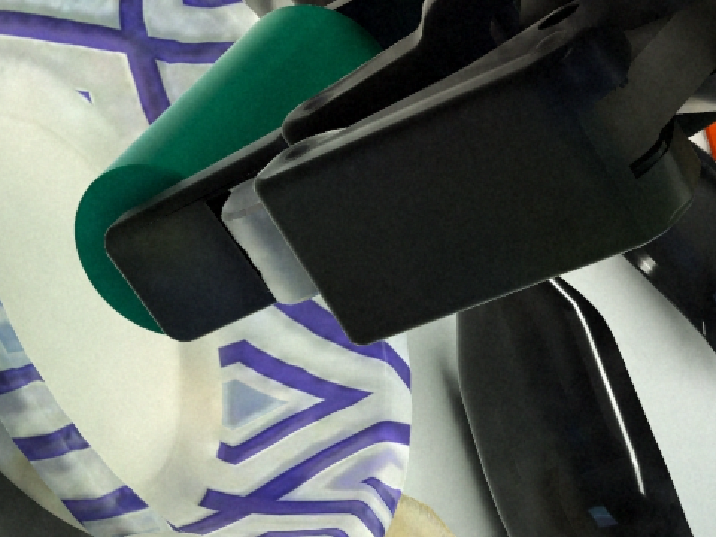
How far is the surface at (539, 422) from the surface at (573, 84)?
=> approx 36.7 cm
Nearer to camera: the surface at (539, 422), or the surface at (484, 194)?
=> That would be the surface at (484, 194).
Tell me the distance from the camera to the surface at (23, 266).
=> 67.1 cm, roughly.
Need depth of the surface at (82, 315) from the camera.
=> It's roughly 68.1 cm from the lens.
